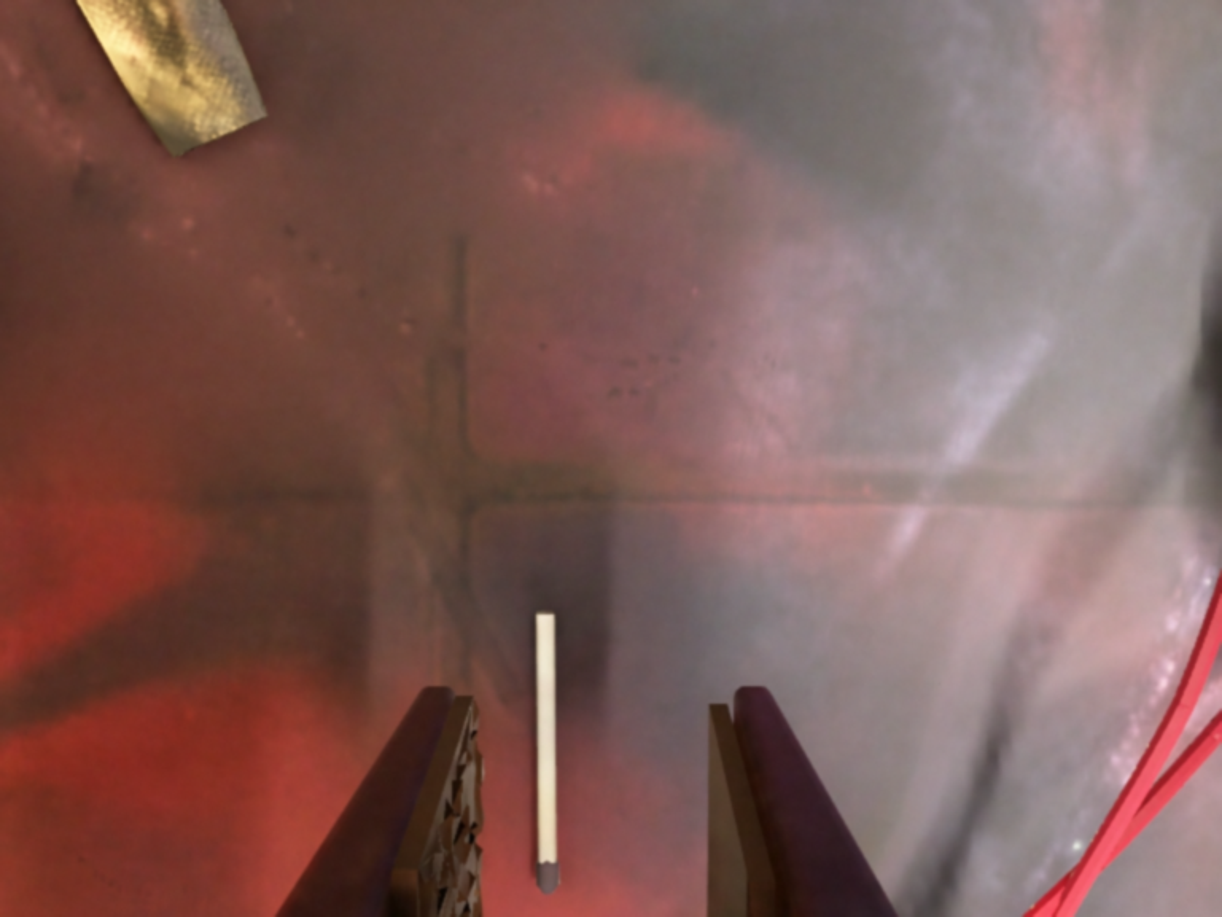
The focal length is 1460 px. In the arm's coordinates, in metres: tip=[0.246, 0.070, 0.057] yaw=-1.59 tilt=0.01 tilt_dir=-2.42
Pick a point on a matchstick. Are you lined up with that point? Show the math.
Matchstick: pixel (546, 882)
Where the gripper would land: (596, 694)
Gap right in the image ≈ -0.007 m
Gap up in the image ≈ -0.026 m
Image right, in the arm's axes = (cos(yaw), sin(yaw)) = (cos(-1.59), sin(-1.59)) = (-0.019, -1.000)
Image up, in the arm's axes = (-sin(yaw), cos(yaw)) = (1.000, -0.019)
Move = gap right × image right + gap up × image up = -0.007 × (-0.019, -1.000) + (-0.026) × (1.000, -0.019) = (-0.026, 0.007) m
Target = tip + move = (0.246, 0.070) + (-0.026, 0.007) = (0.220, 0.077) m
Length of the move = √((-0.026)² + 0.007²) = 0.027 m
Lined up (within 0.02 m)? 0.027 ≥ 0.02, so no
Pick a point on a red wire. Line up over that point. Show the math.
Red wire: pixel (1189, 694)
Where the gripper would land: (596, 694)
Gap right in the image ≈ 0.070 m
Gap up in the image ≈ 0.007 m
Image right, in the arm's axes = (cos(yaw), sin(yaw)) = (cos(-1.59), sin(-1.59)) = (-0.019, -1.000)
Image up, in the arm's axes = (-sin(yaw), cos(yaw)) = (1.000, -0.019)
Move = gap right × image right + gap up × image up = 0.070 × (-0.019, -1.000) + 0.007 × (1.000, -0.019) = (0.006, -0.070) m
Target = tip + move = (0.246, 0.070) + (0.006, -0.070) = (0.252, 0.000) m
Length of the move = √(0.006² + (-0.070)²) = 0.070 m
Lined up to begin with (within 0.02 m)? 0.070 ≥ 0.02, so no
